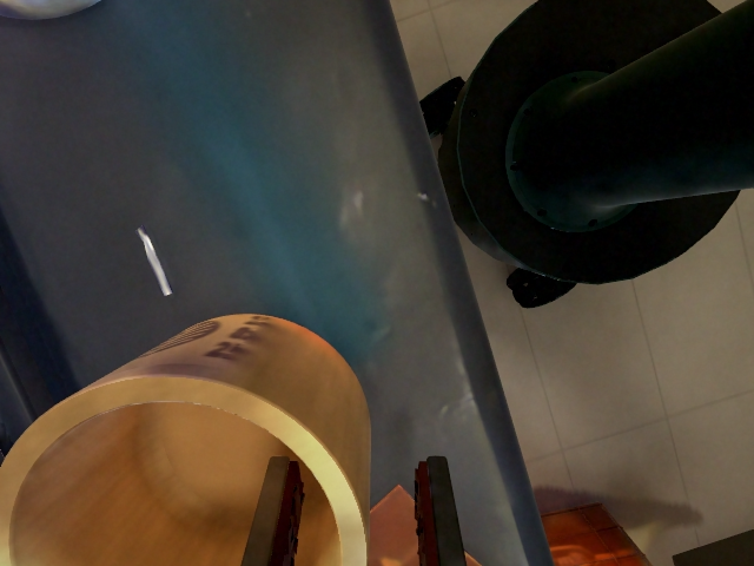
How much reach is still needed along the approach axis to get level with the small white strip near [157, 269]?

2.3 inches

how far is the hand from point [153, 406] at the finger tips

3.1 inches

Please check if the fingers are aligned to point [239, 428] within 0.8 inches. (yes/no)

no

